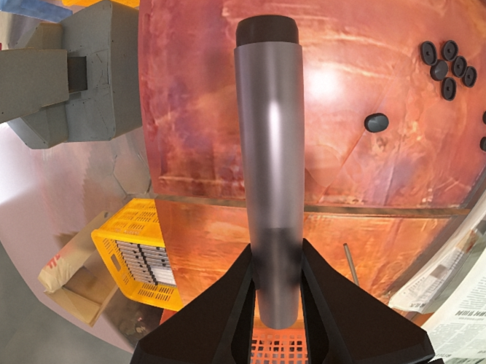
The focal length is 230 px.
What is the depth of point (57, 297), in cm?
75.2
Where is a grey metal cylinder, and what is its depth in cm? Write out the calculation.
Pixel: (269, 175)
Edge pixels: (243, 173), (304, 169)
Apparent size = sqrt((304 - 243)^2 + (173 - 169)^2) = 61 px
Actual size ≈ 2.1 cm
Depth = focal length * actual size / apparent size = 230 * 2.1 / 61 = 7.9 cm
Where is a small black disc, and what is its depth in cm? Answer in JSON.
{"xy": [450, 50], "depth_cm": 12.4}
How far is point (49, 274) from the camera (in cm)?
61.7
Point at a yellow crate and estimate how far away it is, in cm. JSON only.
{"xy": [153, 236], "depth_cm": 75.9}
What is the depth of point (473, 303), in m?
0.173
